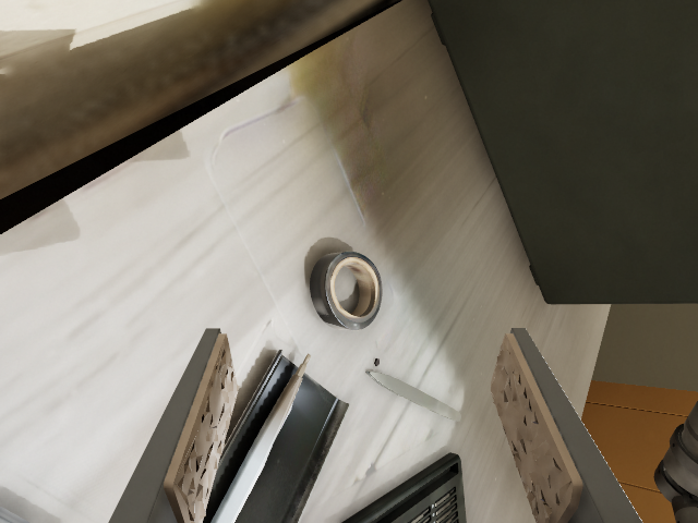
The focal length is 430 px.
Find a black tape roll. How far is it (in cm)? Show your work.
Position in the image: (323, 301)
Edges: (346, 251), (346, 330)
Size in pixels = 330 − 251 = 79 px
Real size ≈ 4.9 cm
Distance from the camera = focal length × real size ÷ size in pixels = 430 × 4.9 ÷ 79 = 26.7 cm
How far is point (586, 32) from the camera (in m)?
0.328
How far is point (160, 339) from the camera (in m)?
0.202
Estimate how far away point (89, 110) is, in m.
0.476
